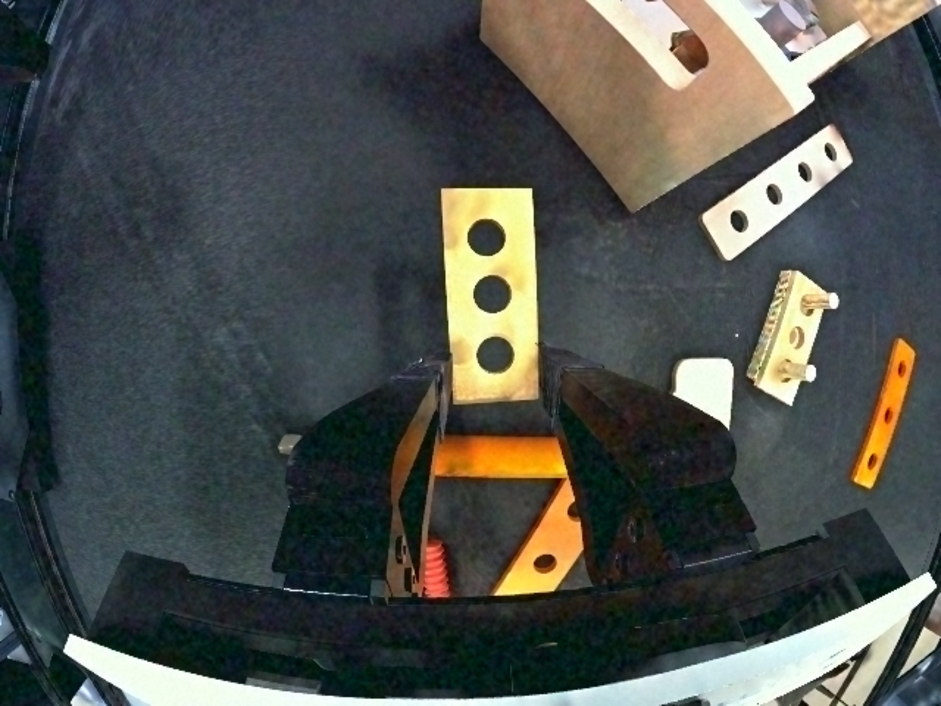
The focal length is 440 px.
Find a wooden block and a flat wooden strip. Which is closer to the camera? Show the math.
Wooden block: pixel (515, 318), depth ≈ 14.0 cm
Flat wooden strip: pixel (747, 197), depth ≈ 19.8 cm
Comparison: 14.0 < 19.8
Closer: wooden block
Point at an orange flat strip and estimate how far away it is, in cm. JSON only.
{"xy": [874, 444], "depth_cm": 21.2}
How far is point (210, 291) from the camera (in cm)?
20.6
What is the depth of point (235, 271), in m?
0.205
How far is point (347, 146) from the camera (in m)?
0.200
